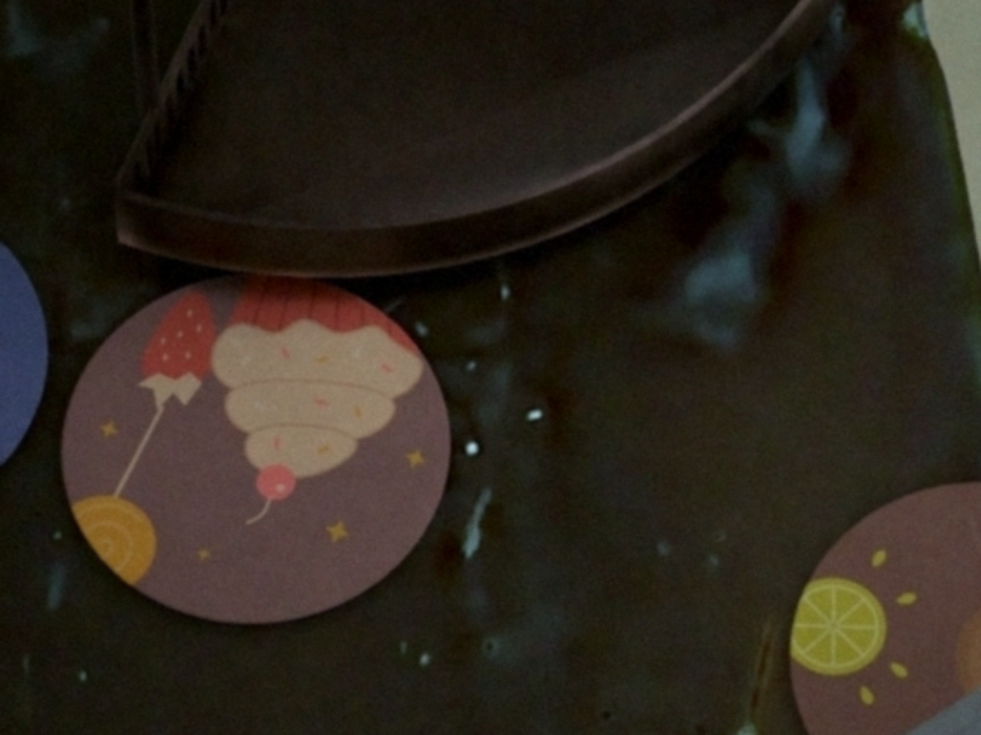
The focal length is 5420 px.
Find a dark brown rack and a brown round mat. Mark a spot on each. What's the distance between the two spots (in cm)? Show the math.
Dark brown rack: pixel (437, 66), depth ≈ 228.2 cm
Brown round mat: pixel (214, 387), depth ≈ 223.6 cm
Offset across the image ≈ 16.2 cm
Depth offset = 228.2 - 223.6 = 4.6 cm
Distance = √(offset across the image² + depth offset²) = √(16.2² + 4.6²) = 16.8 cm
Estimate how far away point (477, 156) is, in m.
2.26
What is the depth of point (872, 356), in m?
2.25
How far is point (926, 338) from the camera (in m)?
2.26
